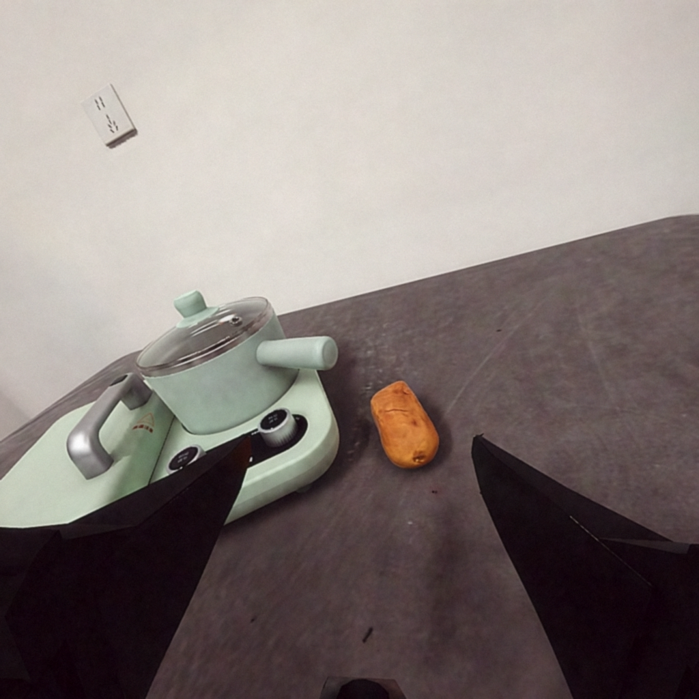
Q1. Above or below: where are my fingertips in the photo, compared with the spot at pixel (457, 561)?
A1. above

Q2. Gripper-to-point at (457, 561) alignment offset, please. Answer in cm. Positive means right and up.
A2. [+6.8, -12.6]

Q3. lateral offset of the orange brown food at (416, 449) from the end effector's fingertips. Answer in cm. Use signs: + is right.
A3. +4.8

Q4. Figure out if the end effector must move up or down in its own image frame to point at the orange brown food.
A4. down

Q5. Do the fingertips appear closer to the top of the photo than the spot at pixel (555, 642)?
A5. yes

